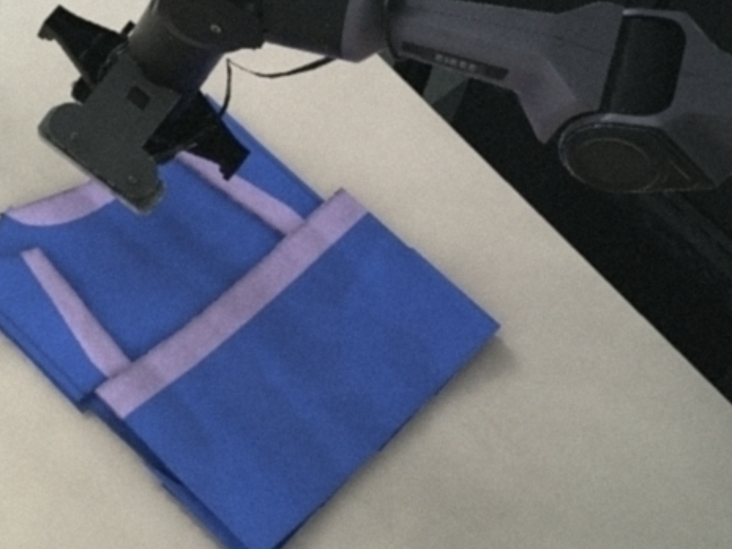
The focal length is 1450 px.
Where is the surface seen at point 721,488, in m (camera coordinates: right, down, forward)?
(0.256, 0.154, 1.052)

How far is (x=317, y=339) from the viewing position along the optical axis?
1040mm

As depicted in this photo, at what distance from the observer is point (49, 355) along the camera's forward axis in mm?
995

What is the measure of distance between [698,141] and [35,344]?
0.470 meters

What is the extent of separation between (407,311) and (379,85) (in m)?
0.217

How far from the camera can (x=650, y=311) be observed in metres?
1.518

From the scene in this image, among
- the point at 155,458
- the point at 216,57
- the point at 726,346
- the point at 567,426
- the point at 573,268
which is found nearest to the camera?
the point at 216,57

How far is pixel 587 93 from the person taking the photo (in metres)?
0.805

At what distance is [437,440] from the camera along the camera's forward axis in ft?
3.374

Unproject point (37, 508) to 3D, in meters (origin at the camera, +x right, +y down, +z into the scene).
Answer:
(-0.216, 0.154, 0.948)

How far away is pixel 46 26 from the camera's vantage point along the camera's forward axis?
966 millimetres

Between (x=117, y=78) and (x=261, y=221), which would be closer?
(x=117, y=78)

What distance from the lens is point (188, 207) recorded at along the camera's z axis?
108.2 centimetres

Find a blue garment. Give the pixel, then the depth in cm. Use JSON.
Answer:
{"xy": [292, 377], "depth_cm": 102.1}

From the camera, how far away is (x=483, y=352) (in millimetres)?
1072

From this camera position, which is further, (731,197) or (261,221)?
(731,197)

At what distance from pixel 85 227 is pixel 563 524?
40.3cm

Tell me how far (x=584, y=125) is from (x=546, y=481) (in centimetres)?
31.8
